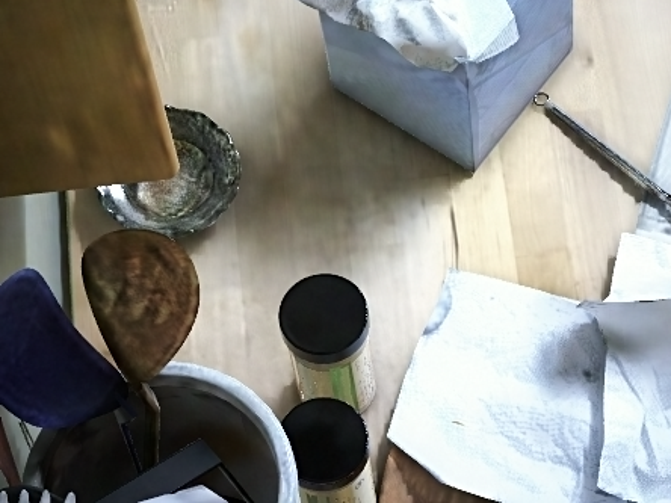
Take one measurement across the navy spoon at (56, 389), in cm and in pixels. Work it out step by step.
True size ≈ 5.5 cm
Opposite edges: (20, 419), (101, 354)
Size in pixels = √((101 − 20)² + (419 − 354)²) = 104 px
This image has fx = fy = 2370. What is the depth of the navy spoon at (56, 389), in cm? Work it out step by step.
Distance = focal length × true size / size in pixels = 2370 × 5.5 / 104 = 125.3 cm
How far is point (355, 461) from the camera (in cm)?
127.7
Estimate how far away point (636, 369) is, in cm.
137.4
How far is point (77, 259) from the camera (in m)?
1.461
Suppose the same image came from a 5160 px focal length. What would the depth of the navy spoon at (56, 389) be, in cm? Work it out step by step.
Distance = focal length × true size / size in pixels = 5160 × 5.5 / 104 = 272.9 cm
